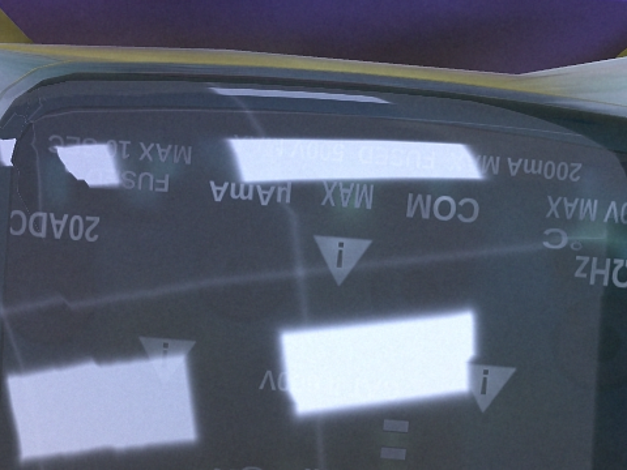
Depth estimate for the point at <81, 37>, please.
Around 186 mm.

How far is the point at <402, 42> from me, looking through this camera?
Around 178 mm.

Compute the depth of the point at <208, 30> in camera coordinates.
Around 178 mm.

I need to know: is the point at <383, 33> over 100 mm from the camera?
Yes.

